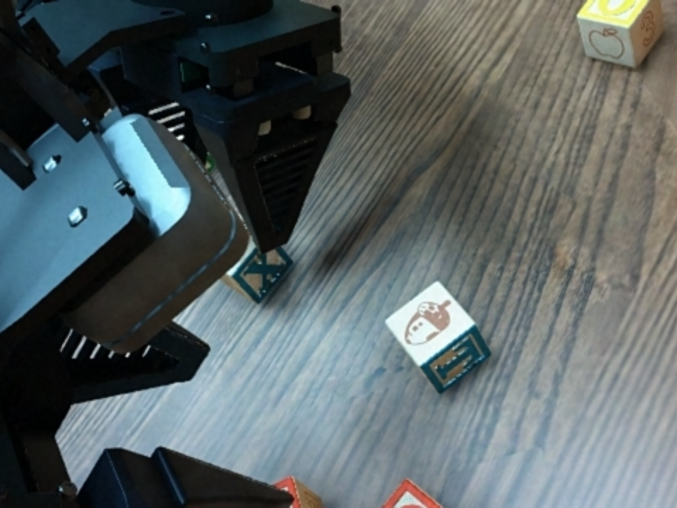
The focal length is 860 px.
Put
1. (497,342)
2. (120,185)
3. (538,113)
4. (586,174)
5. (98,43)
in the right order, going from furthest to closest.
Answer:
(538,113)
(586,174)
(497,342)
(98,43)
(120,185)

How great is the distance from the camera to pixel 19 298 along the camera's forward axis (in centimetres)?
17.5

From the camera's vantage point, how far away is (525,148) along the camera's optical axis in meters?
0.436

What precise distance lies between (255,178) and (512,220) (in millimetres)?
135

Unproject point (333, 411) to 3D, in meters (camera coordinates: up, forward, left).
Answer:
(-0.072, 0.396, 0.002)

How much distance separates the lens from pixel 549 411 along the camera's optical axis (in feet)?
1.168

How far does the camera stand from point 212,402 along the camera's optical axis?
16.76 inches

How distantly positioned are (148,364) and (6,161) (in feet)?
0.406

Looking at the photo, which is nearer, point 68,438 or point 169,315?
point 169,315

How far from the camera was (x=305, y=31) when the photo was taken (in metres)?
0.331

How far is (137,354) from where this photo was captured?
294 millimetres

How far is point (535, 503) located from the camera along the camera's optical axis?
1.108 feet

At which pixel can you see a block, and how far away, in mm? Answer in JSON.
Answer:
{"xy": [432, 336], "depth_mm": 360}

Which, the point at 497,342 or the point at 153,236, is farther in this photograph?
the point at 497,342

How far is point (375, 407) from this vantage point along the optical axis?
15.31 inches

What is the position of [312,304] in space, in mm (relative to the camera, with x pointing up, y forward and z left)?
(-25, 435, 13)

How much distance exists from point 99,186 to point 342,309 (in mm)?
255

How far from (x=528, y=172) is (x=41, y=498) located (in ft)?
0.996
